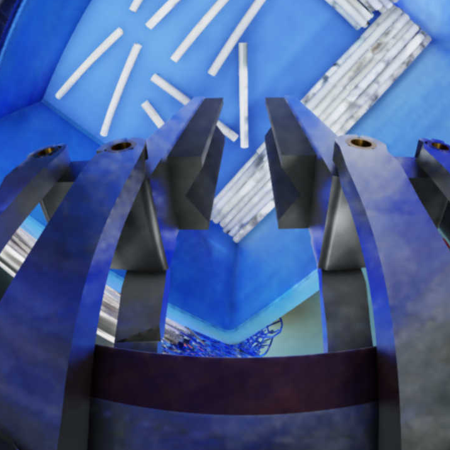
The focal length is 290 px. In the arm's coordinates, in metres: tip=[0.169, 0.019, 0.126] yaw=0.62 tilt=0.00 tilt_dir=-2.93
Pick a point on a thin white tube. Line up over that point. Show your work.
Thin white tube: at (243, 69)
Going straight down, the gripper lands at: (245, 97)
Error right in the image ≈ -0.001 m
Error up in the image ≈ 0.016 m
Image right, in the arm's axes = (cos(yaw), sin(yaw)) = (cos(0.62), sin(0.62)) = (0.814, 0.581)
Image up, in the arm's axes = (-sin(yaw), cos(yaw)) = (-0.581, 0.814)
Move = error right · image right + error up · image up = -0.001 · (0.814, 0.581) + 0.016 · (-0.581, 0.814) = (-0.010, 0.012) m
Target = tip + move = (0.169, 0.019) + (-0.010, 0.012) = (0.159, 0.031) m
Length of the move = √((-0.010)² + 0.012²) = 0.016 m
Lined up to begin with (within 0.02 m)? 0.016 < 0.02, so yes
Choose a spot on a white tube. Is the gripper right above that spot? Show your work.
White tube: at (253, 11)
Going straight down, the gripper lands at: (245, 97)
Error right in the image ≈ 0.005 m
Error up in the image ≈ 0.048 m
Image right, in the arm's axes = (cos(yaw), sin(yaw)) = (cos(0.62), sin(0.62)) = (0.814, 0.581)
Image up, in the arm's axes = (-sin(yaw), cos(yaw)) = (-0.581, 0.814)
Move = error right · image right + error up · image up = 0.005 · (0.814, 0.581) + 0.048 · (-0.581, 0.814) = (-0.024, 0.042) m
Target = tip + move = (0.169, 0.019) + (-0.024, 0.042) = (0.145, 0.061) m
Length of the move = √((-0.024)² + 0.042²) = 0.048 m
Lined up (within 0.02 m)? 0.048 ≥ 0.02, so no
